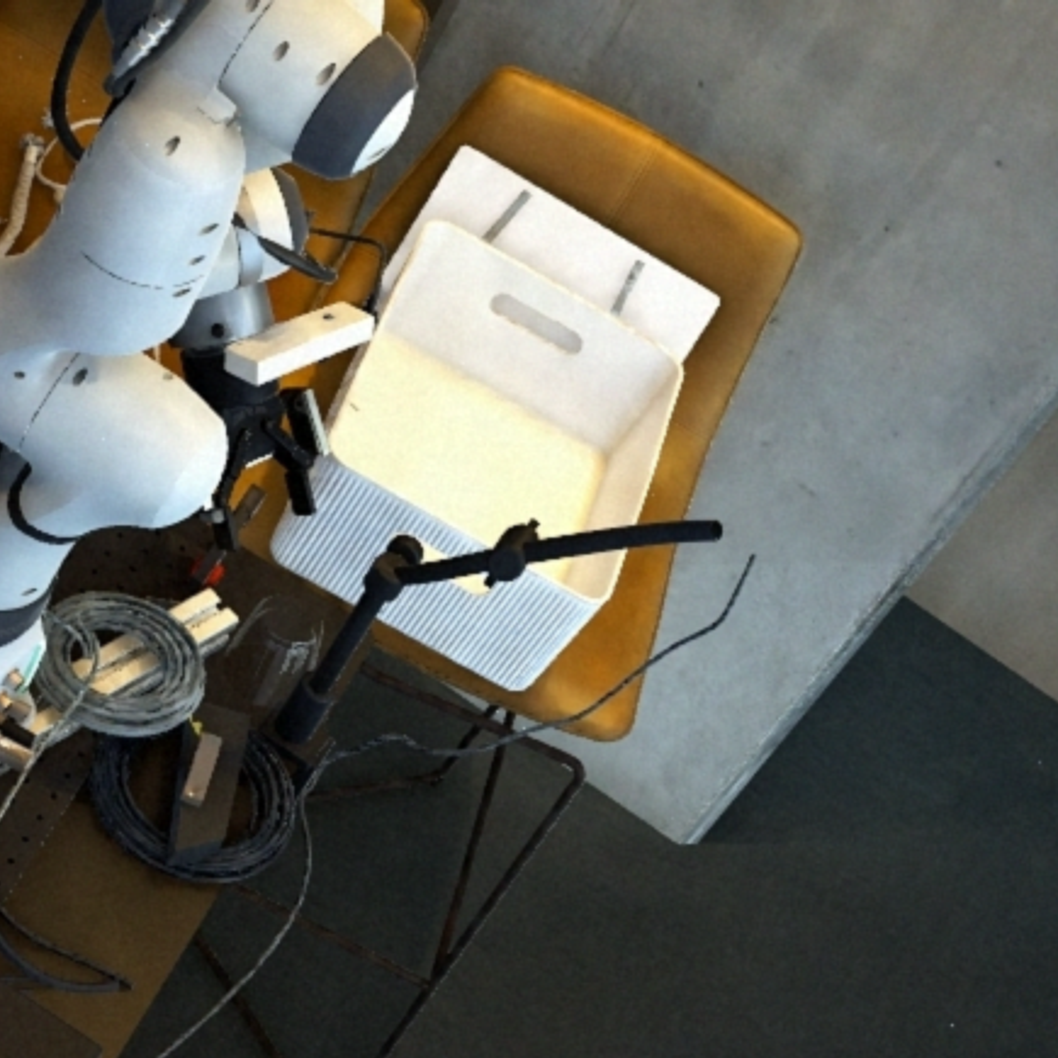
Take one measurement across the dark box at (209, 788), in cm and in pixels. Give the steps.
Physical size ≈ 4.8 cm
Endpoints: (177, 781), (235, 794)
Apparent size = √((235 - 177)² + (794 - 781)²) = 59 px
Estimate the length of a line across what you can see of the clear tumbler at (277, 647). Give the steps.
Physical size ≈ 9.4 cm
Endpoints: (241, 695), (308, 606)
Apparent size = √((308 - 241)² + (695 - 606)²) = 111 px
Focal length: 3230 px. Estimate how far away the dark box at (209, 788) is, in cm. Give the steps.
Depth = focal length × physical size / apparent size = 3230 × 4.8 / 59 = 262.8 cm
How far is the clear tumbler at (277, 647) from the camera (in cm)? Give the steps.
Depth = focal length × physical size / apparent size = 3230 × 9.4 / 111 = 273.5 cm
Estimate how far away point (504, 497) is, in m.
3.149
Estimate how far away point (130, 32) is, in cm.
209.9
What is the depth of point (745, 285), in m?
3.194
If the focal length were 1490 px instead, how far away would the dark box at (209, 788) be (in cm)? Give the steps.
Depth = focal length × physical size / apparent size = 1490 × 4.8 / 59 = 121.2 cm
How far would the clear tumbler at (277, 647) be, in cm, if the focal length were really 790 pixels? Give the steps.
Depth = focal length × physical size / apparent size = 790 × 9.4 / 111 = 66.9 cm
